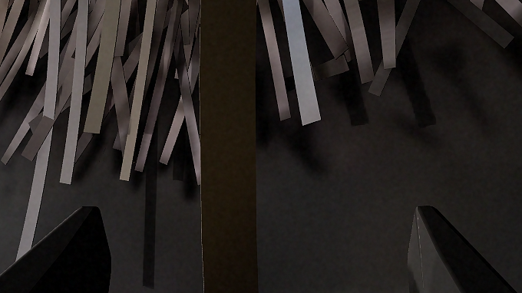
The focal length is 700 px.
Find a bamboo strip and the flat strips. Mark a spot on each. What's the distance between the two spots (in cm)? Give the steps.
Bamboo strip: pixel (234, 288), depth: about 14.6 cm
Flat strips: pixel (163, 62), depth: about 51.1 cm
Offset across the image: about 12.9 cm
Depth offset = 51.1 - 14.6 = 36.5 cm
Total distance = sqrt(offset across the image^2 + depth offset^2) = sqrt(12.9^2 + 36.5^2) = 38.7 cm
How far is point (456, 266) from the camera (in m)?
0.09
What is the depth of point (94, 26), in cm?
53.3
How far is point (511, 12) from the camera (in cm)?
39.0
